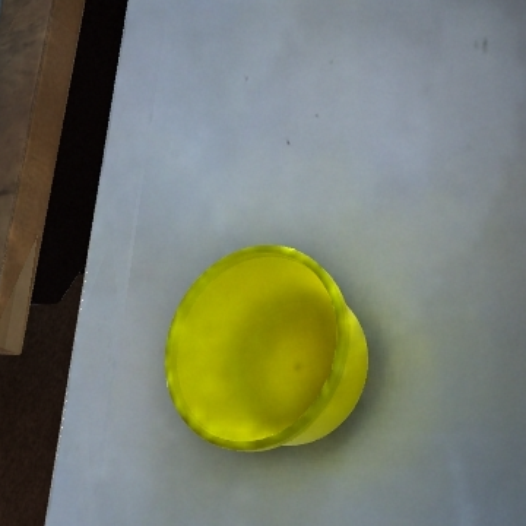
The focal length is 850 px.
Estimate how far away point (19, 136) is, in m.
0.54
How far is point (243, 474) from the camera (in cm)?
27.0
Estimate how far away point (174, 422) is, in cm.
29.2
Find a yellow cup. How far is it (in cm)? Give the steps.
Position in the image: (250, 367)
Endpoints: (209, 268), (312, 441)
Size in the image = sqrt((312 - 209)^2 + (441 - 268)^2) = 201 px
Real size ≈ 5.9 cm
Distance from the camera = focal length * real size / size in the image = 850 * 5.9 / 201 = 25.0 cm
